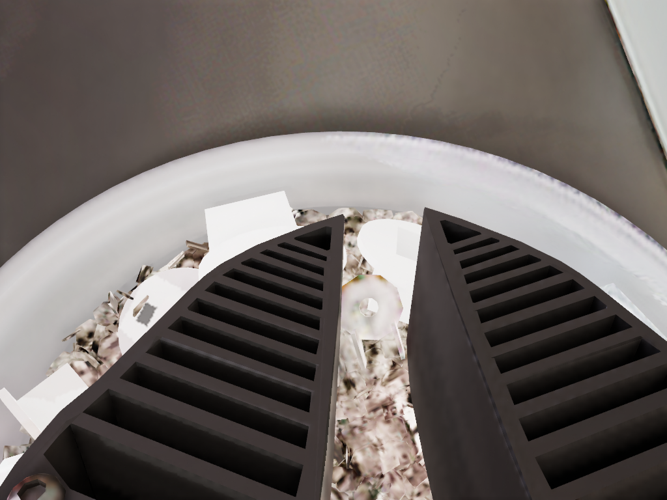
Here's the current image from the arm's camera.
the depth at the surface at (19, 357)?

0.157 metres

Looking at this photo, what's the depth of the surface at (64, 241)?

0.135 metres

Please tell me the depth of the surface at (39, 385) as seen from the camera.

0.144 metres

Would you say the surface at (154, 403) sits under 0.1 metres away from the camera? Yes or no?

yes

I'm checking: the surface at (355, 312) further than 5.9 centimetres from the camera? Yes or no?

yes

